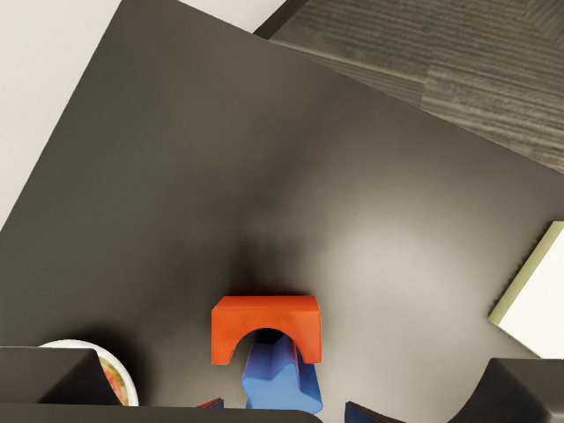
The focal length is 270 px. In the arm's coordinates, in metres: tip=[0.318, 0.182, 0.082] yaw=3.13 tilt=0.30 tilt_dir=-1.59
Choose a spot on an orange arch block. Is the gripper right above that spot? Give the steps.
Orange arch block: pixel (250, 312)
Going straight down, the gripper lands at: (284, 368)
Error right in the image ≈ -0.019 m
Error up in the image ≈ 0.045 m
Image right, in the arm's axes = (cos(yaw), sin(yaw)) = (cos(3.13), sin(3.13)) = (-1.000, 0.012)
Image up, in the arm's axes = (-sin(yaw), cos(yaw)) = (-0.012, -1.000)
Move = error right · image right + error up · image up = -0.019 · (-1.000, 0.012) + 0.045 · (-0.012, -1.000) = (0.018, -0.045) m
New position = tip + move = (0.318, 0.182) + (0.018, -0.045) = (0.336, 0.137) m
Distance to move = √(0.018² + (-0.045)²) = 0.048 m
Lined up (within 0.02 m)? 0.048 ≥ 0.02, so no
